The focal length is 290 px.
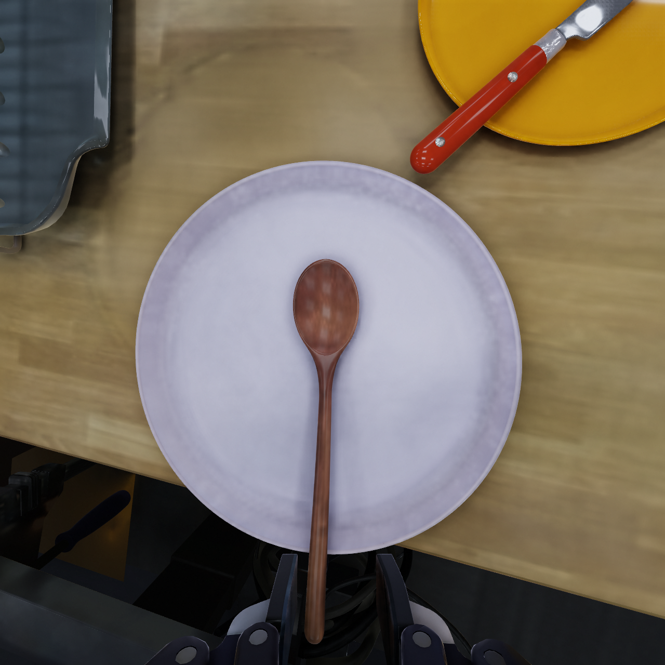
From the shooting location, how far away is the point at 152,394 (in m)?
0.209

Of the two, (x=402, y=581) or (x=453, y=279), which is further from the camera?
(x=453, y=279)

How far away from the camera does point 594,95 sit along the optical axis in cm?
16.5

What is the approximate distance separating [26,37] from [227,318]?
0.241 meters

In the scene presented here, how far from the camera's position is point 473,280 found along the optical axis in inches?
7.05

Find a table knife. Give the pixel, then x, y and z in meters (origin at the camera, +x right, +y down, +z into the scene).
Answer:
[594, 13], at (0.139, -0.170, 0.157)

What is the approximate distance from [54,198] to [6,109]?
84 mm

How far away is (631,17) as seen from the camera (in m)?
0.160

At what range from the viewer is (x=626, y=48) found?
0.528ft

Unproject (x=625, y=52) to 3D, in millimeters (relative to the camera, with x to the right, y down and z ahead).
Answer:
(161, -154, 161)

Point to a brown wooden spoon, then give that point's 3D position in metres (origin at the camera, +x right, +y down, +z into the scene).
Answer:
(316, 290), at (-0.010, -0.028, 0.193)

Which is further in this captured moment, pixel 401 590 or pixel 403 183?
pixel 403 183

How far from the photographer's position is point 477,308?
181 millimetres

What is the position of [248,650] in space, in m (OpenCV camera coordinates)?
(-0.023, 0.088, 0.081)

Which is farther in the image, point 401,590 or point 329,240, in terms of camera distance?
point 329,240

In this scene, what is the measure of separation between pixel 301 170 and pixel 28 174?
200mm

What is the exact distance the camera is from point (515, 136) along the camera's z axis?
0.544 feet

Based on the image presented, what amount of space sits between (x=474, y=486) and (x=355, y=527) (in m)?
0.083

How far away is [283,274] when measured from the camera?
0.201 metres

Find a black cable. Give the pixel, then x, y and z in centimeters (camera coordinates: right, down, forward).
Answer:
(305, 651), at (-1.9, 22.3, 20.5)
